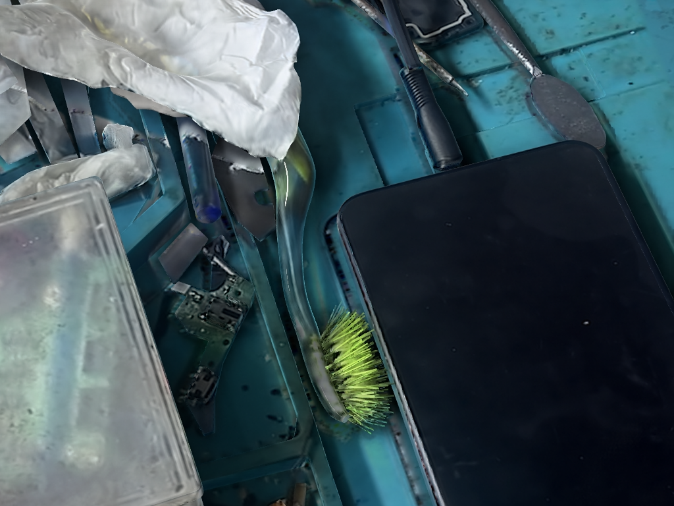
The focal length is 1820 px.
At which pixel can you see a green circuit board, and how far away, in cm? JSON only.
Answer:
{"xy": [201, 309], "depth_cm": 46.0}

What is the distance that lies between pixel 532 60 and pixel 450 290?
8.3 cm

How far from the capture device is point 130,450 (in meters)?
0.380

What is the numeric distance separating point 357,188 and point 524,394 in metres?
0.083

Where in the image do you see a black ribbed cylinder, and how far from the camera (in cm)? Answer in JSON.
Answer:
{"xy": [431, 138], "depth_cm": 47.8}

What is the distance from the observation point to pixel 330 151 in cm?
48.9

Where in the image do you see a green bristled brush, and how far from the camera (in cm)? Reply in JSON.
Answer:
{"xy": [355, 354], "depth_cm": 43.7}

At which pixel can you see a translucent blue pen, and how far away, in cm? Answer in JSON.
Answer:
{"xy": [201, 168], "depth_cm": 47.1}

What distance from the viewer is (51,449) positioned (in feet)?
1.252

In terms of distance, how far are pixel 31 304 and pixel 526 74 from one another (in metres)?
0.167

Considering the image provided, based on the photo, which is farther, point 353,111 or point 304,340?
point 353,111

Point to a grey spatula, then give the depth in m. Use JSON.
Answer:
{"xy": [584, 126], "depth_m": 0.483}

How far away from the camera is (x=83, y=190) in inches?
16.52

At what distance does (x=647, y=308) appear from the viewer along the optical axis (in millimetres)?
440

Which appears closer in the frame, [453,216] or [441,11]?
[453,216]

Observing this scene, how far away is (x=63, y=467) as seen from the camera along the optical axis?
0.379m

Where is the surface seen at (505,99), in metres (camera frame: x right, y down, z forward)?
(0.046, -0.042, 0.498)

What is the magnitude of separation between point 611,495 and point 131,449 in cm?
11.1

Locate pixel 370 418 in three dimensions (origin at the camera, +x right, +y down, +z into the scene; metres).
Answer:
(0.008, 0.040, 0.436)

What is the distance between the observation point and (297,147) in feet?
1.553

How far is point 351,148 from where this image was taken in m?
0.489

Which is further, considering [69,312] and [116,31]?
[116,31]
